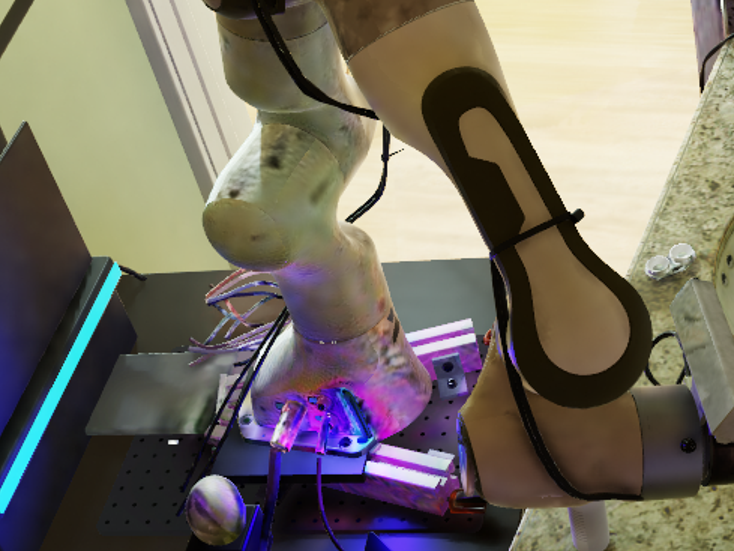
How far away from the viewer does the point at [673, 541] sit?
4.5 feet
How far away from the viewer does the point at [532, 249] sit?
3.3 feet
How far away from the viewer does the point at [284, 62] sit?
3.7 feet
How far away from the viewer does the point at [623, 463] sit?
3.5 feet
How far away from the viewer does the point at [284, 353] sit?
5.3 feet
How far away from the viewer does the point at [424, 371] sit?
5.5 feet
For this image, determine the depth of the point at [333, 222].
4.8 feet
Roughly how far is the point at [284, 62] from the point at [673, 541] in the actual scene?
1.9 feet
